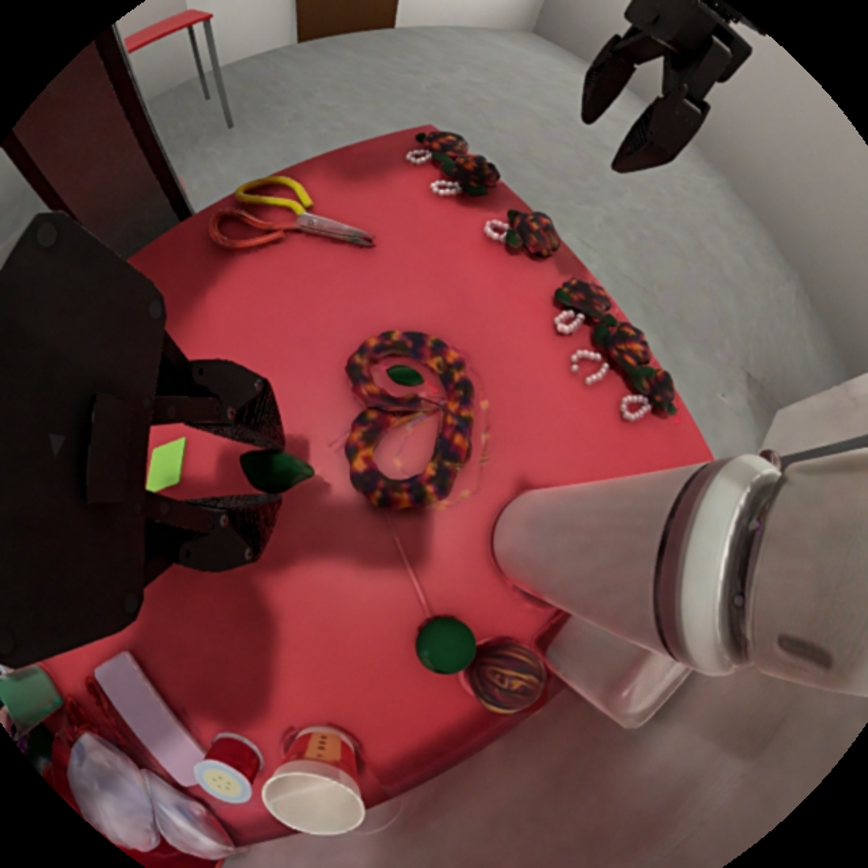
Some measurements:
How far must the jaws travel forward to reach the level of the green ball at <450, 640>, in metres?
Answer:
0.045 metres
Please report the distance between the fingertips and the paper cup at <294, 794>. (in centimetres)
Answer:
25.7 centimetres
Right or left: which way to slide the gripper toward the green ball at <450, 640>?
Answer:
Right
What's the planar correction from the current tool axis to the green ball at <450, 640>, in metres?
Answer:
Right by 0.100 metres / down by 0.114 metres
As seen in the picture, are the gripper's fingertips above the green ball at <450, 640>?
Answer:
Yes
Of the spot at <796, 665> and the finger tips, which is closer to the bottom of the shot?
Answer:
The spot at <796, 665>
